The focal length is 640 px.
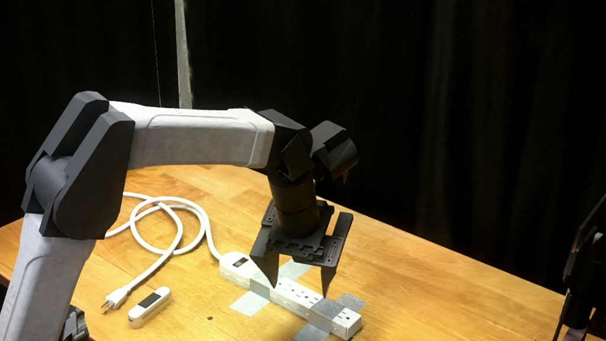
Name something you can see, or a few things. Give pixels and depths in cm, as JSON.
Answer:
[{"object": "white rounded bar", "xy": [138, 312], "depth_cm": 103.1}, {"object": "white power cord", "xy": [116, 296], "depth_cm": 107.3}]

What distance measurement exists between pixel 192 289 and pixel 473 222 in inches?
21.57

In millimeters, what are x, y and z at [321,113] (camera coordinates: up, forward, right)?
(123, 1369, 39)

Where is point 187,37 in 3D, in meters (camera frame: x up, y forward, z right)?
(0.331, 1.584, -0.288)

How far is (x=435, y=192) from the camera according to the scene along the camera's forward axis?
1.25 metres

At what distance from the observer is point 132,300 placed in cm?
109.6

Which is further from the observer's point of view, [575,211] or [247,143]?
[575,211]

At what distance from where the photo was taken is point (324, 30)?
50.66 inches

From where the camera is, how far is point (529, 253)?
3.918 feet

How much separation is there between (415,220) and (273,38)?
49.6 cm

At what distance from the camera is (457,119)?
3.847 feet

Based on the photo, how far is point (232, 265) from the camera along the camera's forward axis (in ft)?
3.75

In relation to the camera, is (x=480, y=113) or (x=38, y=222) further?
(x=480, y=113)

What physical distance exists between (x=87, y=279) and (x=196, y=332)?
0.25 m

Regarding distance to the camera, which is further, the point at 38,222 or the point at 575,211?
the point at 575,211

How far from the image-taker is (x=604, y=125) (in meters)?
1.03

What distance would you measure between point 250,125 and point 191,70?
96.0cm

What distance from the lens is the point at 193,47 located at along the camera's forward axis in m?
1.57
